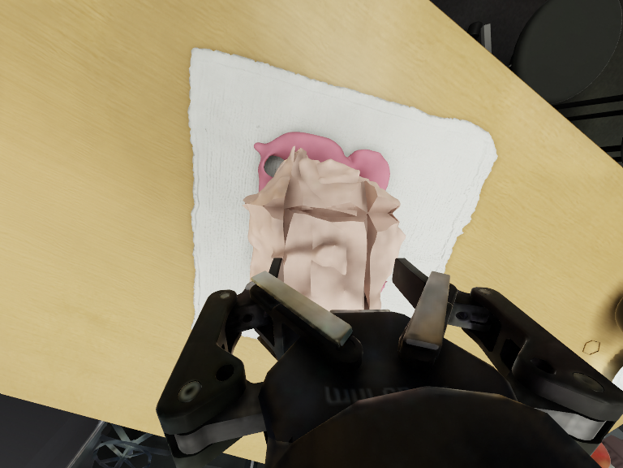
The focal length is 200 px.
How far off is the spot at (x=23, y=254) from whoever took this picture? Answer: Around 31.4 centimetres.
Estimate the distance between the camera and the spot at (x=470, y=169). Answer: Around 28.8 centimetres.
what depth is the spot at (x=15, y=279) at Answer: Around 32.8 centimetres.
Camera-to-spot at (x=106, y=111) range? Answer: Around 25.6 centimetres.
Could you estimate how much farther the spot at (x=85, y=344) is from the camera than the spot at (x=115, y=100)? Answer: Around 12.1 centimetres.
